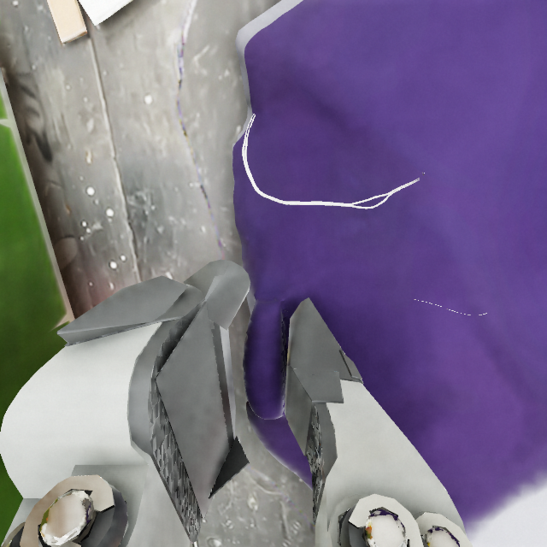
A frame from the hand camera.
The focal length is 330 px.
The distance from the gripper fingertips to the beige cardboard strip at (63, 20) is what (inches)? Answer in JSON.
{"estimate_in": 4.8}
